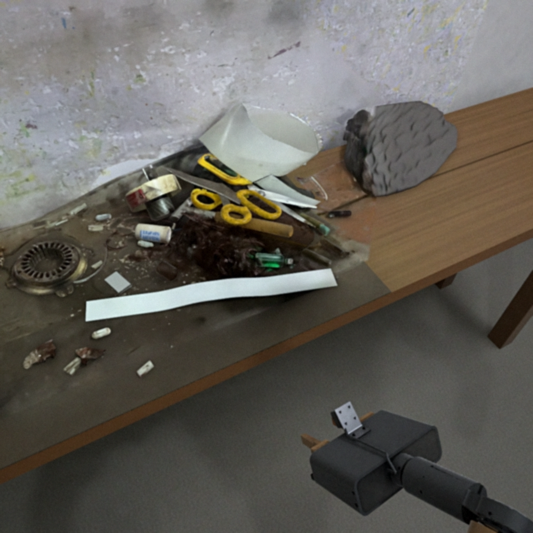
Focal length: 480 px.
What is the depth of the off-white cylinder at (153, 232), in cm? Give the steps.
Actual size ≈ 6.4 cm
Opposite edges: (135, 230), (170, 235)
Apparent size = √((170 − 135)² + (235 − 230)²) = 35 px
Depth = focal length × actual size / apparent size = 480 × 6.4 / 35 = 87.8 cm
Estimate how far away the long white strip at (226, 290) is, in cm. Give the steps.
Actual size ≈ 41.9 cm
Opposite edges: (86, 310), (333, 275)
Apparent size = √((333 − 86)² + (310 − 275)²) = 249 px
Depth = focal length × actual size / apparent size = 480 × 41.9 / 249 = 80.8 cm
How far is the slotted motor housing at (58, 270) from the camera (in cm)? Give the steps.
Actual size ≈ 11.2 cm
Opposite edges: (17, 259), (81, 276)
Apparent size = √((81 − 17)² + (276 − 259)²) = 66 px
Depth = focal length × actual size / apparent size = 480 × 11.2 / 66 = 81.5 cm
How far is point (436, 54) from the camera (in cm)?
118.1
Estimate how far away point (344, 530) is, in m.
1.250
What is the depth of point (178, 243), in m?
0.879
